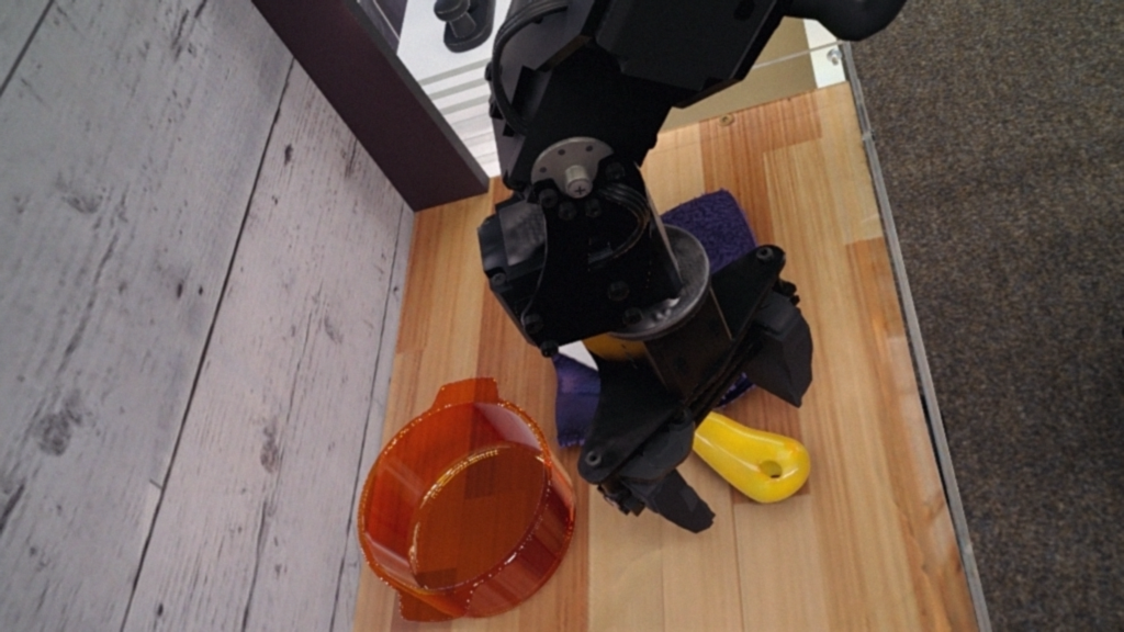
Q: need width of the orange-red container at pixel (x=427, y=504)
A: 8.5 centimetres
Q: The orange-red container at pixel (x=427, y=504) is how far from the camera?
A: 41.9 centimetres
Q: Can you tell how far the knife at pixel (x=748, y=446) is from the camera?
A: 36.0 centimetres
